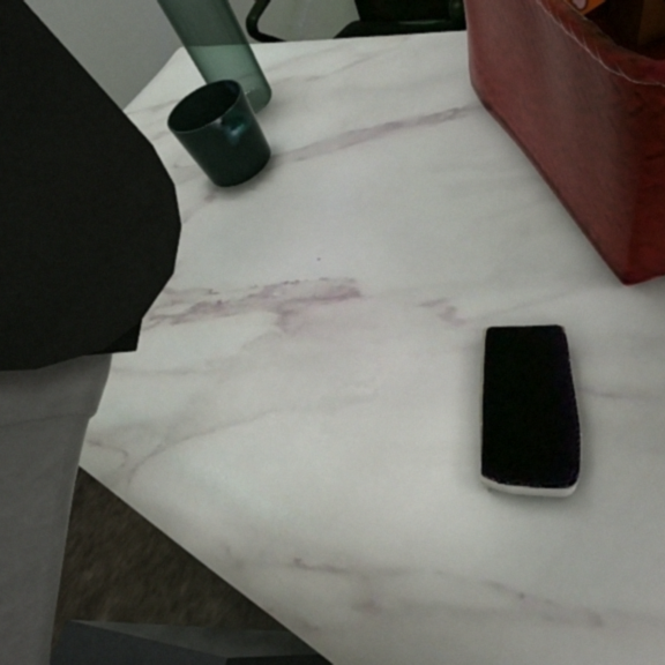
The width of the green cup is 8.8cm.
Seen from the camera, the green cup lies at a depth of 53.7cm.
